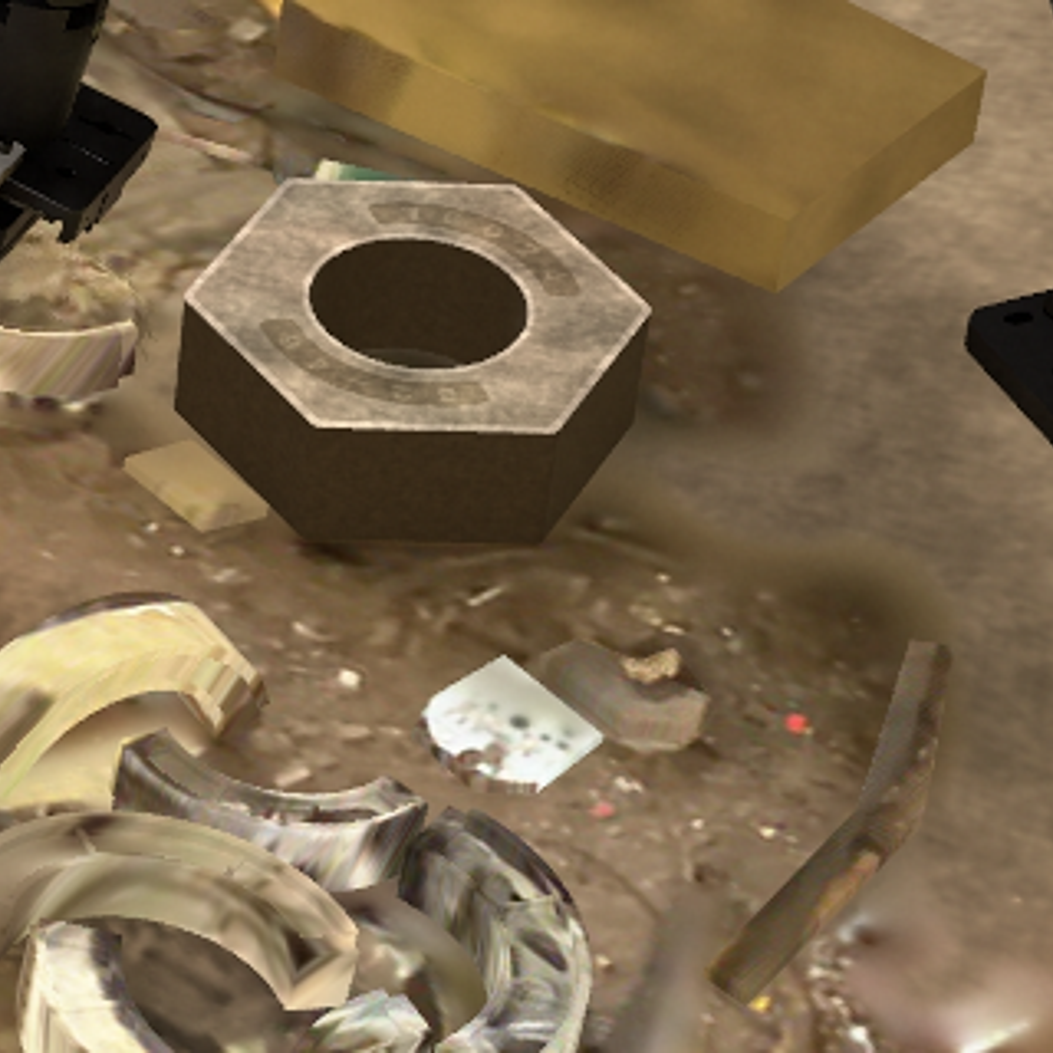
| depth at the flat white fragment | 1.88 m |
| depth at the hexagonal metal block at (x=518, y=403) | 1.95 m |
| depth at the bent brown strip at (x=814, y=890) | 1.84 m |
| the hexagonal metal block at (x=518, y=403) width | 0.15 m |
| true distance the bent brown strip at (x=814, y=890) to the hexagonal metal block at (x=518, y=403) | 0.20 m |
